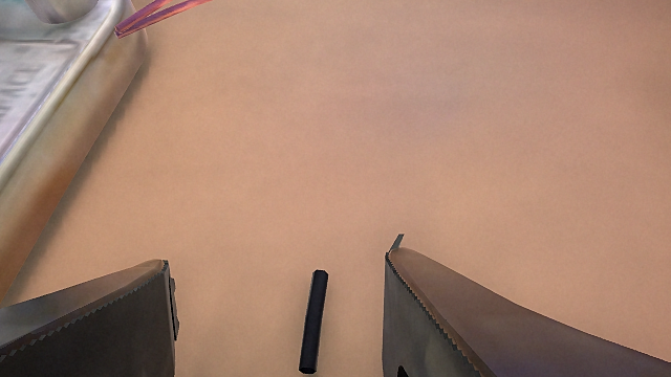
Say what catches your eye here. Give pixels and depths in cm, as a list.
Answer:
- black sleeve (307,341): 9.5 cm

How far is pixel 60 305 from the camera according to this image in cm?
5.4

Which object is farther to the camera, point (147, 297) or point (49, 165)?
point (49, 165)

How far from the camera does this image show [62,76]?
4.90 inches

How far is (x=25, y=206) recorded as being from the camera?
112 mm

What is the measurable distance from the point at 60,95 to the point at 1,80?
1.6 cm

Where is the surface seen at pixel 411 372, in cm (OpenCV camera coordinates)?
(0.8, 1.8, 5.8)

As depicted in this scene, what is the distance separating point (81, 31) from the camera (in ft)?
0.444

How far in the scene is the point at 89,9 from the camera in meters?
0.141

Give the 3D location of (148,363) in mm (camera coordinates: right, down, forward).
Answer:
(-23, 21, 70)

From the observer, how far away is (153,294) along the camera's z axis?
0.071 metres

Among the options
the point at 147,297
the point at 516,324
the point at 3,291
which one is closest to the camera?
the point at 516,324

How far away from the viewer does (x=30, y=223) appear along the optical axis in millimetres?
113

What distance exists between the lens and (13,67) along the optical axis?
12.8 cm

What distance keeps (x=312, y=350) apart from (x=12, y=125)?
0.075m

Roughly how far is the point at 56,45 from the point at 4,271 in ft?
0.178

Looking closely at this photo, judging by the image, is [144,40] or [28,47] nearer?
[28,47]
